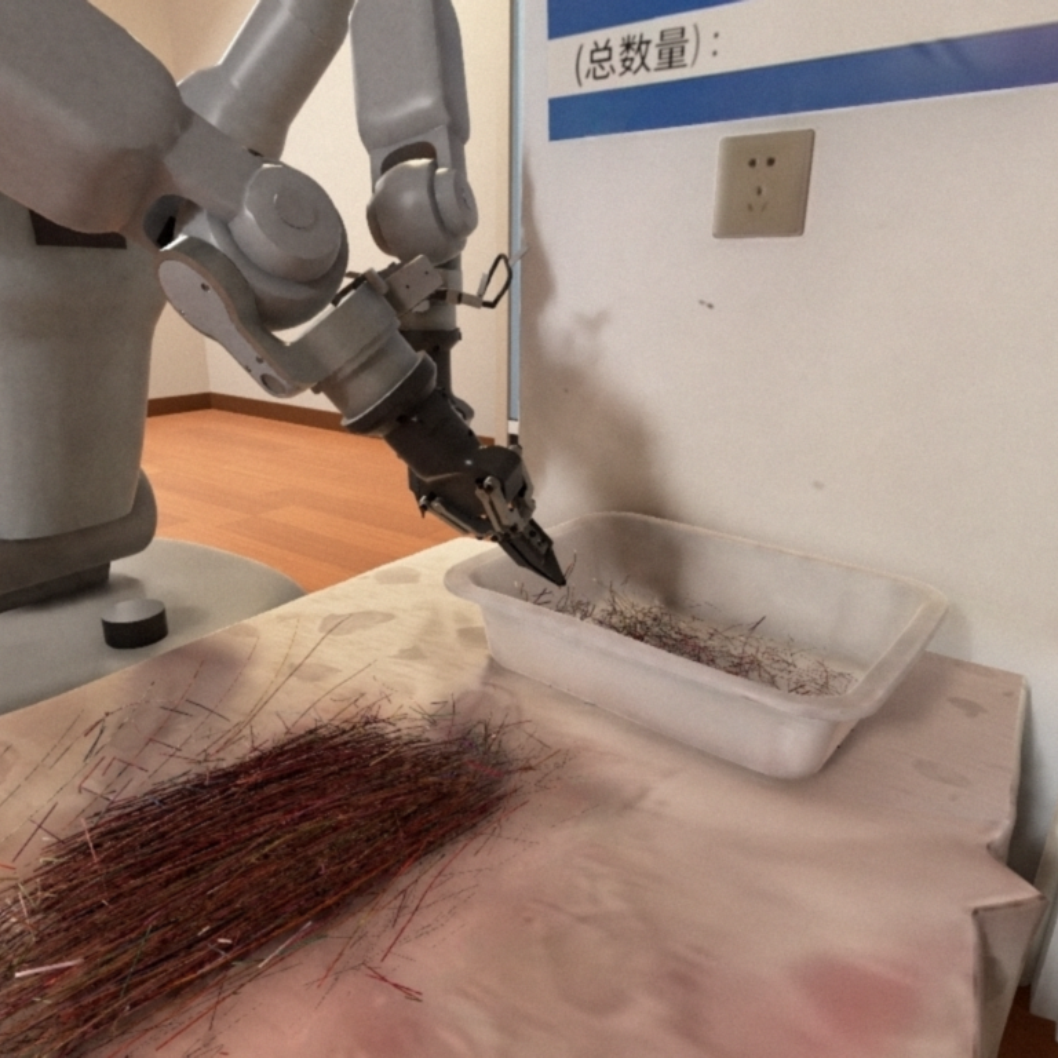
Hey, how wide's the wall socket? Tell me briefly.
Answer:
roughly 8.8 cm
